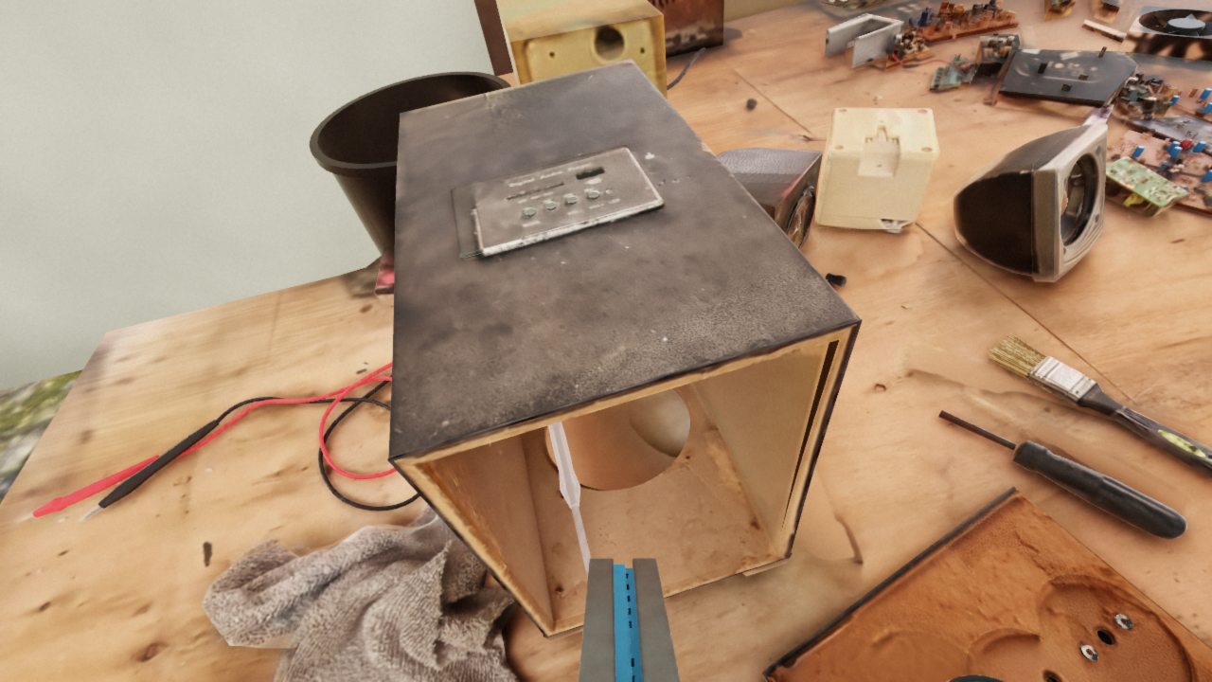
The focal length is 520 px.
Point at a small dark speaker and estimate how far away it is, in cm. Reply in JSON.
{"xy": [1019, 214], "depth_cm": 45.1}
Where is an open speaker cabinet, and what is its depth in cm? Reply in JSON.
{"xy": [569, 225], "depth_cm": 21.4}
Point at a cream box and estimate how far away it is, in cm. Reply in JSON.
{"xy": [897, 147], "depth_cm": 49.4}
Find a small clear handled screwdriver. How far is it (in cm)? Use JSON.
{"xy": [569, 483], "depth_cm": 34.2}
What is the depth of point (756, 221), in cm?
20.4
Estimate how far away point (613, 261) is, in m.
0.199
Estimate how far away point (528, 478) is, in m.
0.362
